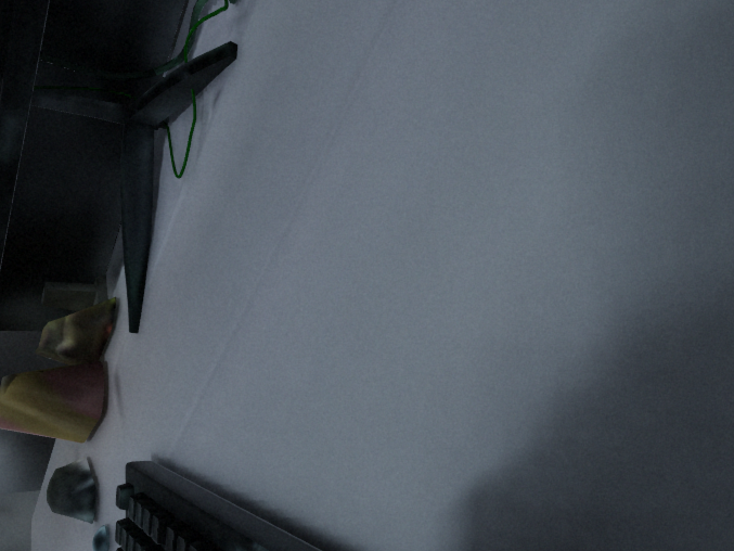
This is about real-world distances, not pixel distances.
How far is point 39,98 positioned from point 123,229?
11.3cm

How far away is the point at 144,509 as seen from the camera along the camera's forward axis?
341mm

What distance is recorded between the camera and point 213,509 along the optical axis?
284 millimetres

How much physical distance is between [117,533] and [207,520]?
16.6 centimetres

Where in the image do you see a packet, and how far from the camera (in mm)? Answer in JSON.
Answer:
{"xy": [72, 343], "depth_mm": 620}

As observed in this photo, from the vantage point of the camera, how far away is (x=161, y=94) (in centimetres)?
44.8

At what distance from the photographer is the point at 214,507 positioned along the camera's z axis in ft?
0.949

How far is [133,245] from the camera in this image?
0.508 m

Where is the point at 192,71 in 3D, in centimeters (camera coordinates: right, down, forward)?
(-12.0, -14.1, 41.2)

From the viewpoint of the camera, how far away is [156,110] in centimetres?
47.6

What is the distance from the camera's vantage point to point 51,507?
58.8cm

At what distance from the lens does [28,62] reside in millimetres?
375

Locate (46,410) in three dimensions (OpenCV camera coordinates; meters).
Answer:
(-0.333, 0.144, 0.593)

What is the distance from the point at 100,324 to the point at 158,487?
0.977ft

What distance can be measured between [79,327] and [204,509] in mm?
384
